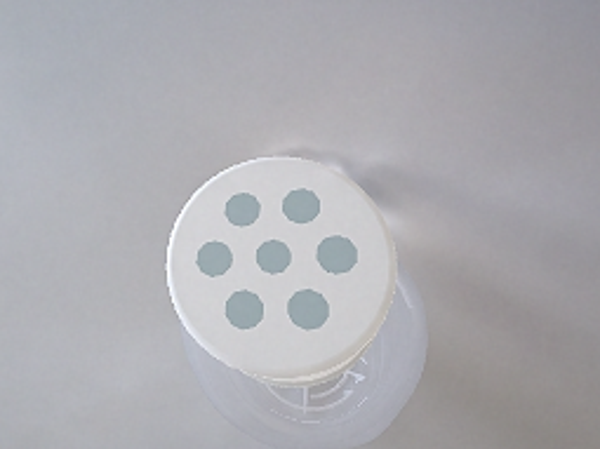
viewer distance to pixel (257, 229):
66 mm.
camera-to-pixel (196, 290) distance:
63 mm.
spatial distance pixel (257, 229) to pixel (220, 252):
6 mm.
camera depth of pixel (267, 320):
62 mm.
pixel (229, 327) depth estimate:
62 mm.
pixel (220, 252) z distance from camera:
65 mm.
pixel (347, 245) z distance from camera:
65 mm.
pixel (267, 297) range from camera:
63 mm.
